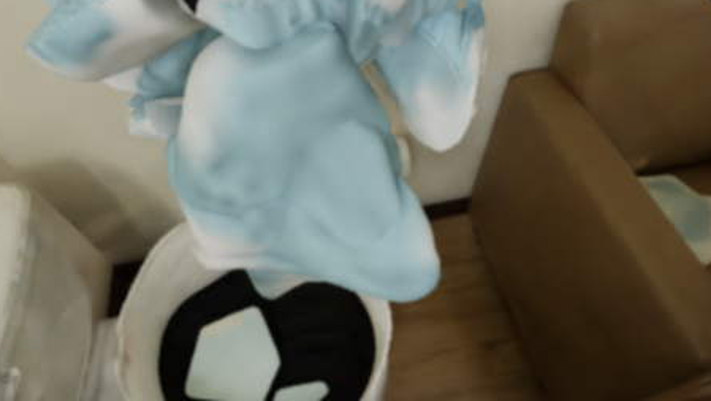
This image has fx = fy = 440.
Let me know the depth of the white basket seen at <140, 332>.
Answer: 70.0 centimetres
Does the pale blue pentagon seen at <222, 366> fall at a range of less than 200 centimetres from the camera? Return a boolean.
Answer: true
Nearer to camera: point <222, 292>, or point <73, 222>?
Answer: point <222, 292>
